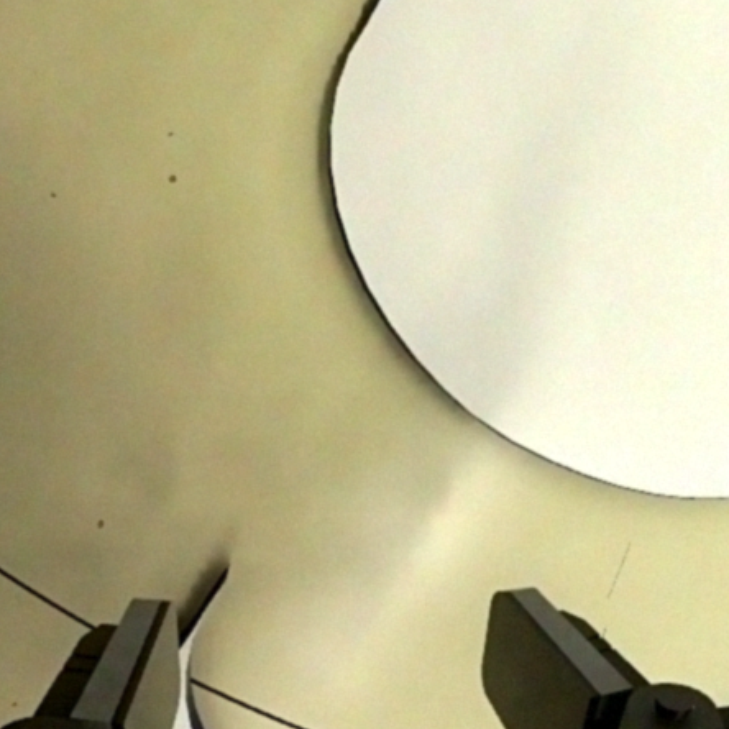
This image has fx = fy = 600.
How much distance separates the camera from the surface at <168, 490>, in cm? 13.1 centimetres
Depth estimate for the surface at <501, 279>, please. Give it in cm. 13.1 centimetres
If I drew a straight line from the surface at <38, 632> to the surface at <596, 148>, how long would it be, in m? 0.186 metres
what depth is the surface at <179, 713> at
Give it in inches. 5.0 inches
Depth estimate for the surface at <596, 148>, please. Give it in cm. 13.2 centimetres
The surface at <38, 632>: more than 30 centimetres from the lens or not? No
